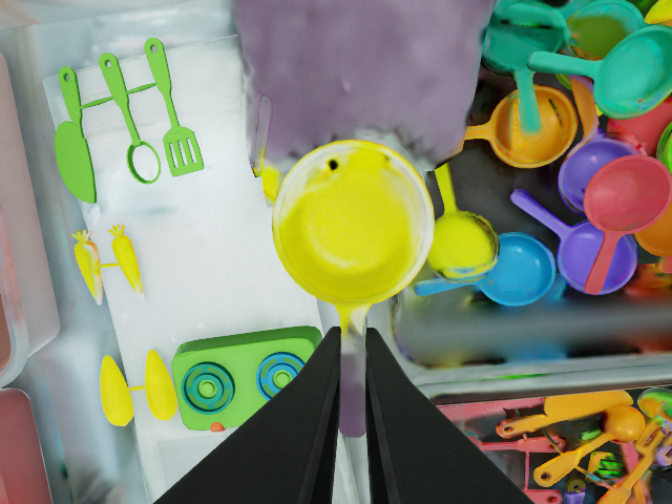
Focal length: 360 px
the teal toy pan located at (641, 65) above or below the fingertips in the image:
above
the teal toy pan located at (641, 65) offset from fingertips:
right: 14.3 cm, up: 7.4 cm, forward: 13.0 cm
